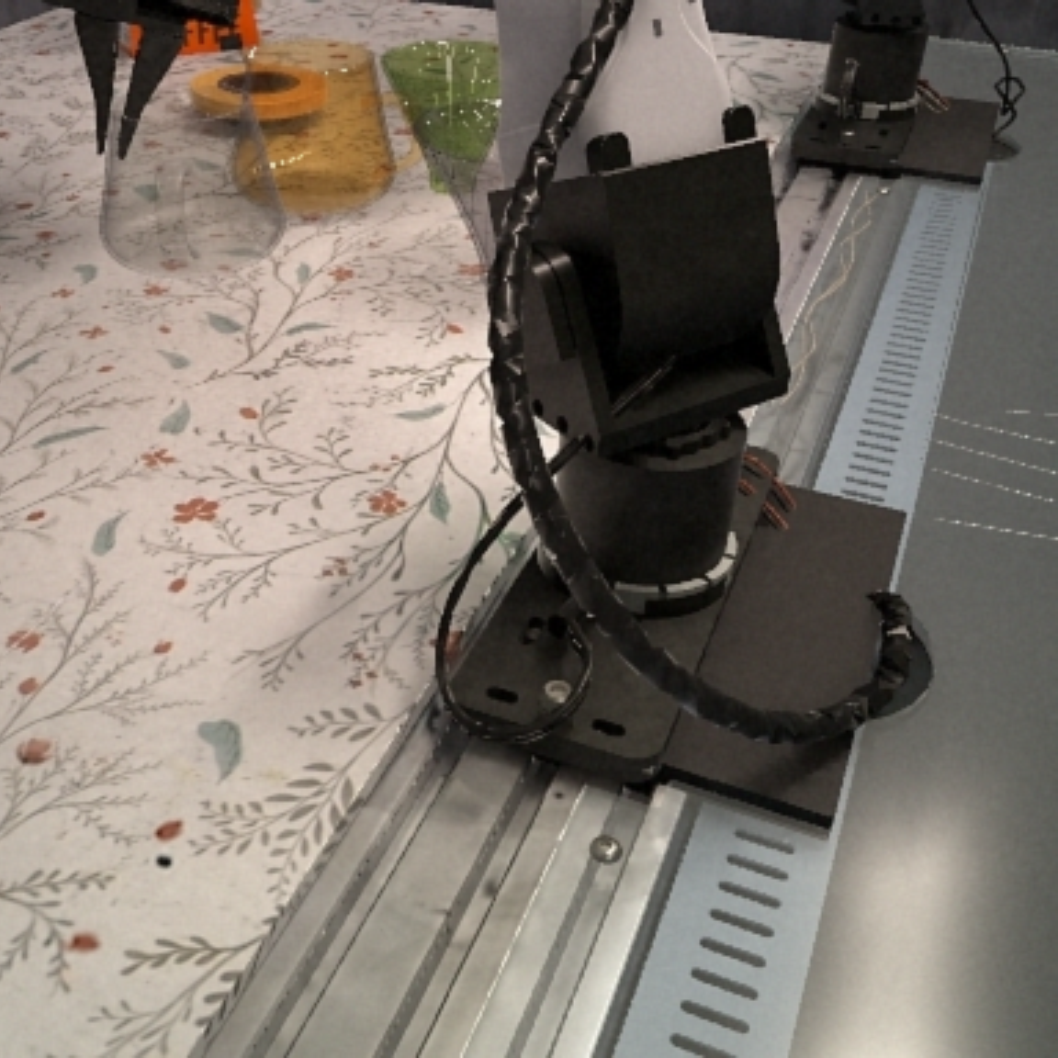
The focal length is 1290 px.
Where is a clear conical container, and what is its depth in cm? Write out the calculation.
Pixel: (180, 199)
Endpoints: (104, 181), (274, 181)
Size in the image = 274 - 104 = 170 px
True size ≈ 9.1 cm
Distance = focal length · true size / size in the image = 1290 · 9.1 / 170 = 69.1 cm
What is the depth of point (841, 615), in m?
0.459
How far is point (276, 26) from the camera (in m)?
1.186
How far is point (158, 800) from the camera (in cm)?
39.3
